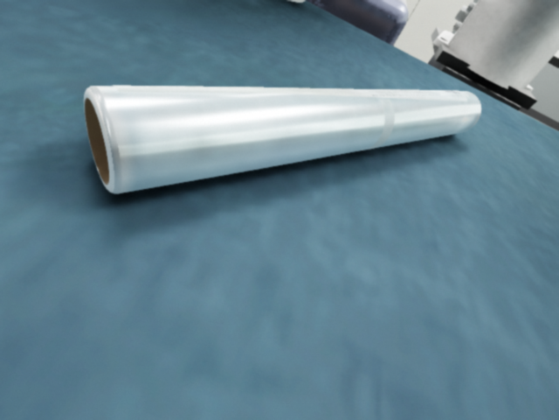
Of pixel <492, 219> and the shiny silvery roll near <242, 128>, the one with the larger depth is pixel <492, 219>.
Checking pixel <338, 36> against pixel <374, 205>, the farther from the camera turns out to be pixel <338, 36>.
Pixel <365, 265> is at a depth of 14 cm.
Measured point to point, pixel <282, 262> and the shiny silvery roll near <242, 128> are 6 cm apart.
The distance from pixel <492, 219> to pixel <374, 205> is 10 cm.
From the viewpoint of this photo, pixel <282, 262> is 13 cm away.
